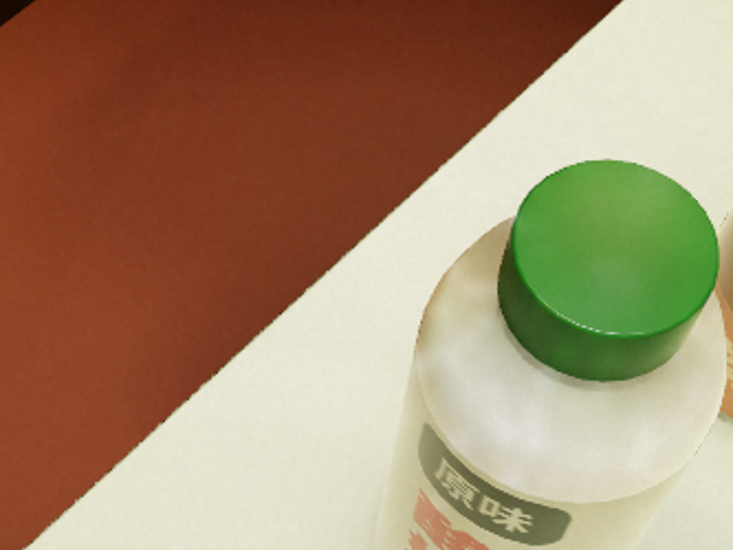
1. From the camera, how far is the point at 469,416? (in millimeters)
About 318mm
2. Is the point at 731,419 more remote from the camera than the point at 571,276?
Yes
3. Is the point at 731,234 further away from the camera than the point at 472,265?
Yes
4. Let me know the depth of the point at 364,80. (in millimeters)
About 821mm
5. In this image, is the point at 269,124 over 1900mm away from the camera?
No
